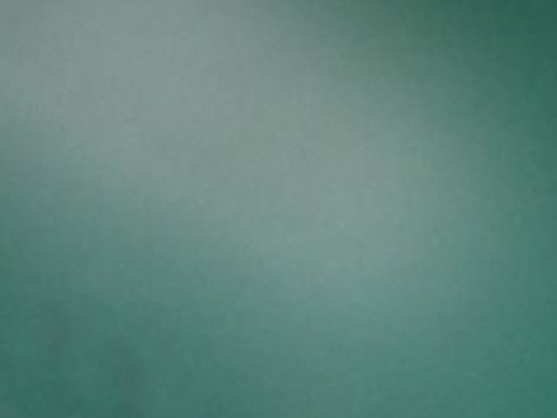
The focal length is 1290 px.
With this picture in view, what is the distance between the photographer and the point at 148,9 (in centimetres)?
18.5

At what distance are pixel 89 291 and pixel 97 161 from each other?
22 mm

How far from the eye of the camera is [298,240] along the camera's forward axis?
212 millimetres

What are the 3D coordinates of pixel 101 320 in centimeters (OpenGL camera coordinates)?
(-2.8, -1.7, -20.3)

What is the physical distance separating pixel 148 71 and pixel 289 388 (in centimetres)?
6.6

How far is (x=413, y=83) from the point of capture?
0.684 feet

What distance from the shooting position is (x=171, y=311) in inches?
8.18

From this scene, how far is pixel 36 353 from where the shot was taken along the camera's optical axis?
20.1cm

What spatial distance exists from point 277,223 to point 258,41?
3.2cm

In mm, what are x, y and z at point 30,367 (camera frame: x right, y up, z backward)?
(-38, -25, -202)

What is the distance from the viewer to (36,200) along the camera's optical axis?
190 mm

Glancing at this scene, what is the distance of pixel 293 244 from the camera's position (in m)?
0.212

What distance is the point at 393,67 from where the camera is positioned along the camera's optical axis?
206mm

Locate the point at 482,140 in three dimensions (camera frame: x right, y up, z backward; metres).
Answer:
(0.035, 0.012, -0.219)

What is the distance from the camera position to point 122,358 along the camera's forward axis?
0.682ft

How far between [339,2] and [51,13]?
0.146 feet
